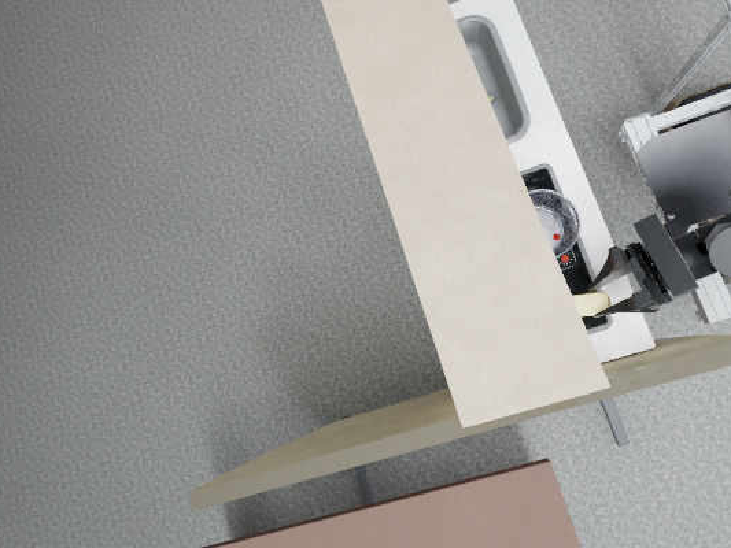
Please determine how far apart the spot at (445, 196) and the silver wire mesh container near (552, 221) are. Answer in a sentence. Answer: Measured point to point, the spot at (445, 196) and the silver wire mesh container near (552, 221) are 46 centimetres apart.
What margin of depth does the spot at (30, 421) have over the spot at (445, 196)? Answer in a sentence. Answer: Relative to the spot at (445, 196), the spot at (30, 421) is further back by 133 centimetres.
From this vantage point, how far off is the silver wire mesh container near (552, 221)? Answer in a sentence. Answer: The distance from the camera to the silver wire mesh container near (552, 221) is 82 centimetres.
Estimate the camera's range to the spot at (257, 393). Answer in a sentence. Answer: From the lens, the spot at (257, 393) is about 160 centimetres away.
Give an estimate of the distance between the spot at (168, 430) and the spot at (199, 530). Answer in a sentence. Answer: The 3D distance between the spot at (168, 430) and the spot at (199, 530) comes to 32 centimetres.
Estimate the camera's range to the spot at (627, 154). Answer in a sentence. Answer: The photo places the spot at (627, 154) at a depth of 146 centimetres.
How far is the spot at (168, 430) from where the picture was taken? Answer in a sentence. Answer: The distance from the camera to the spot at (168, 430) is 165 centimetres.
what is distance of the spot at (200, 156) to the camera
Answer in a sentence. Answer: The scene depth at the spot at (200, 156) is 174 centimetres.
